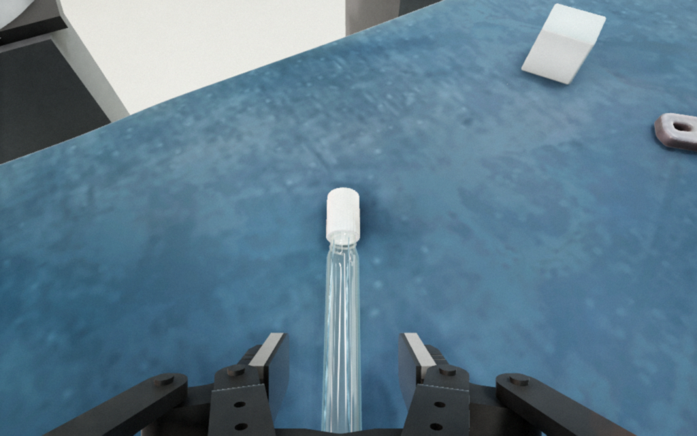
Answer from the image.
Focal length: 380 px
Measure the width of the pale cube from the image.
1.4 in

Find the distance between the clear test tube at column 339, row 405 and the pale cube at column 552, row 56.
10.8 in

What distance is the clear test tube at column 339, row 405 from the camera at?
6.2 in

